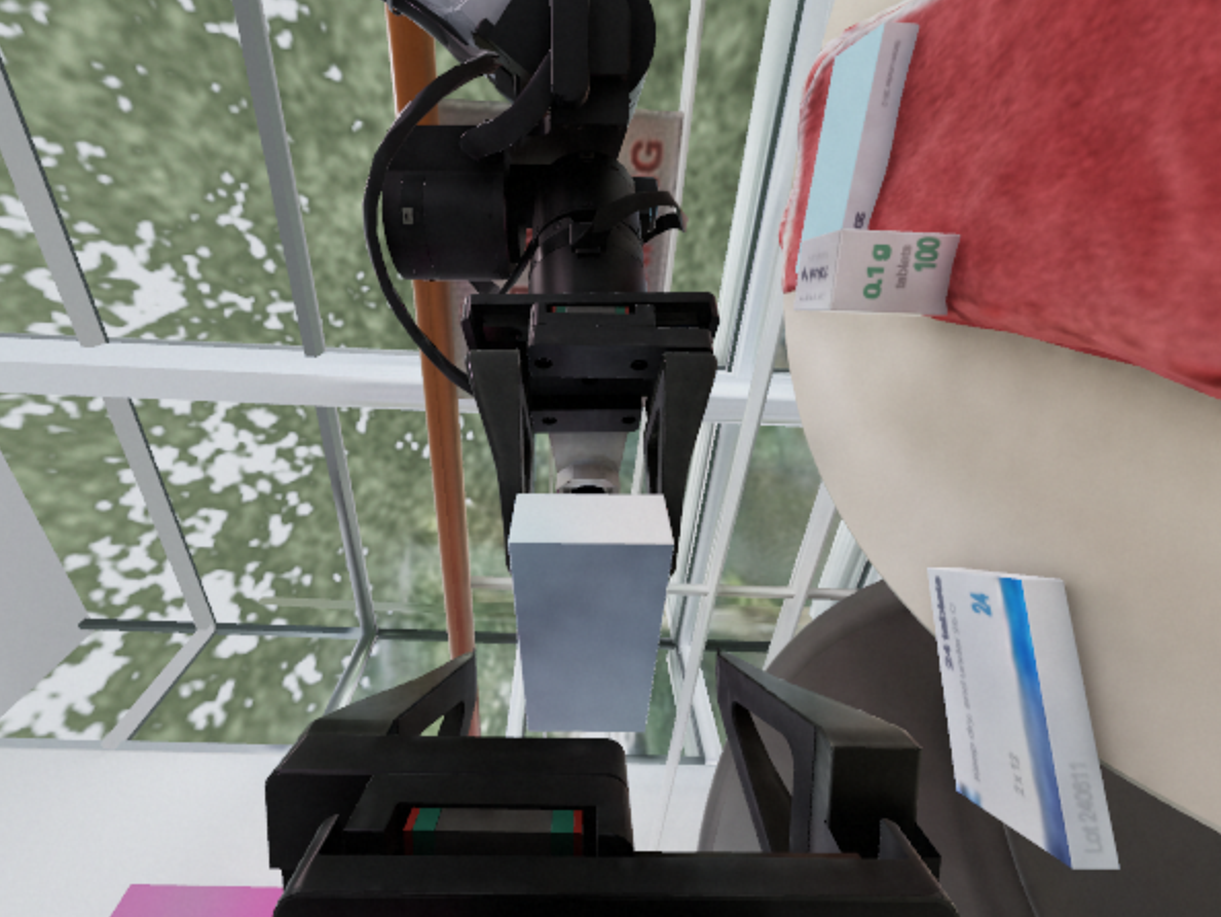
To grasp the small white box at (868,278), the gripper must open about 4.3 centimetres.
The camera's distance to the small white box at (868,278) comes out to 25.5 centimetres.
